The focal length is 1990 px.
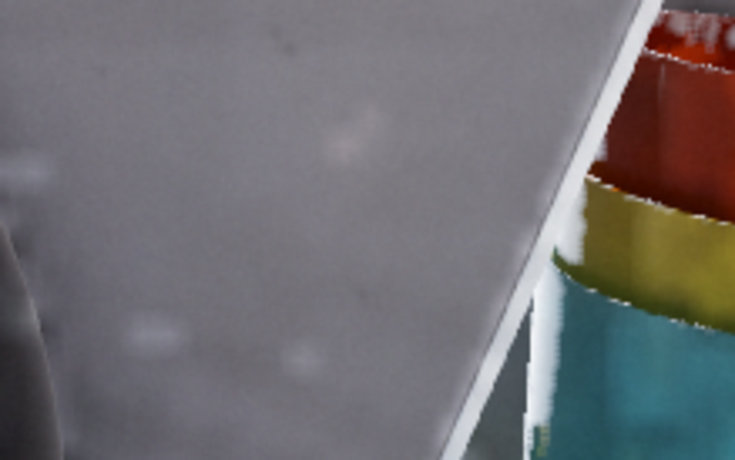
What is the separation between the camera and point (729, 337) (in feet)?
1.259

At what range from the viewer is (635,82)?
0.390 metres

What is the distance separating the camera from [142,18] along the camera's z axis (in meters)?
0.237

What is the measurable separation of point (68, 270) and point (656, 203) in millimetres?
176

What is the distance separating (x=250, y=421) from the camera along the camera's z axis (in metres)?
0.235

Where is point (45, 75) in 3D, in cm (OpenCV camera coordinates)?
(-3.9, -1.9, 24.2)

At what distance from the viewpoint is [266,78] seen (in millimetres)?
232

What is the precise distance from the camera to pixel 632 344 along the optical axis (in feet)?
1.284

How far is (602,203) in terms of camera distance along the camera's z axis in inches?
15.56

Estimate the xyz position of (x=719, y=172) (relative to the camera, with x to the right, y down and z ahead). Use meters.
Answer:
(0.066, -0.011, 0.383)

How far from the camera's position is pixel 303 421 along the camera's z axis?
233 millimetres

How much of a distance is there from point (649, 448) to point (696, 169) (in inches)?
2.20
